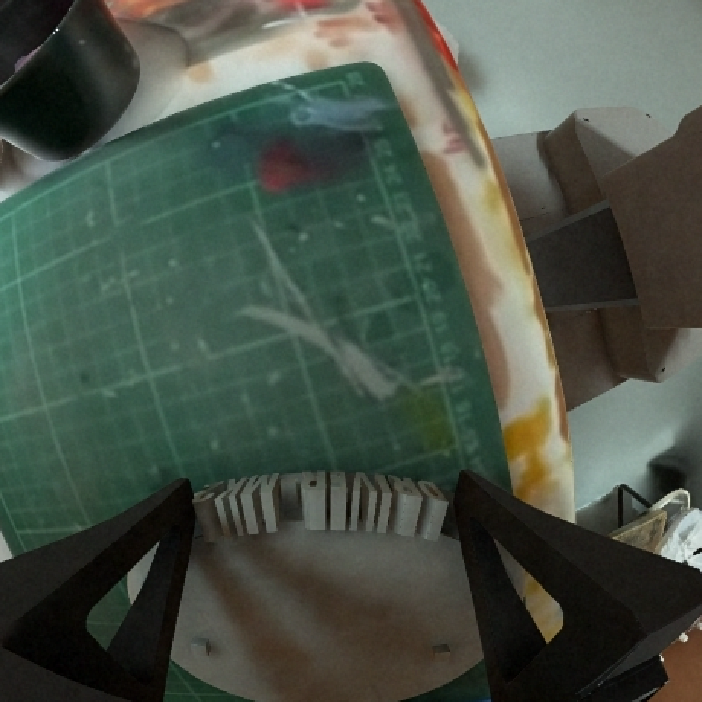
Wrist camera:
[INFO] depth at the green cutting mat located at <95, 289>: 11.1 centimetres.
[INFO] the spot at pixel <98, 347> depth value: 11.2 centimetres.
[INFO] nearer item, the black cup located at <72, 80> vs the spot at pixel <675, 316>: The black cup located at <72, 80>.
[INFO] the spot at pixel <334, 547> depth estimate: 10.6 centimetres.
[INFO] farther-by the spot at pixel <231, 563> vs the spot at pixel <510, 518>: 3.0 centimetres.
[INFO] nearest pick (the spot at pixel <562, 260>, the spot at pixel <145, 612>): The spot at pixel <145, 612>.
